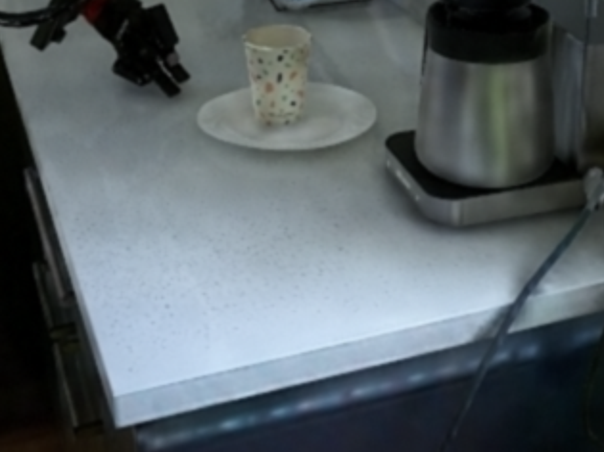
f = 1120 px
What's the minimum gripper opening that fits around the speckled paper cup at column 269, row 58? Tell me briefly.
0.07 m
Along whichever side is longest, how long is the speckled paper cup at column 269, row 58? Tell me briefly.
About 0.13 m.
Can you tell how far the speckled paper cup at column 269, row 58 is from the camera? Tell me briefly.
1.38 m or so.
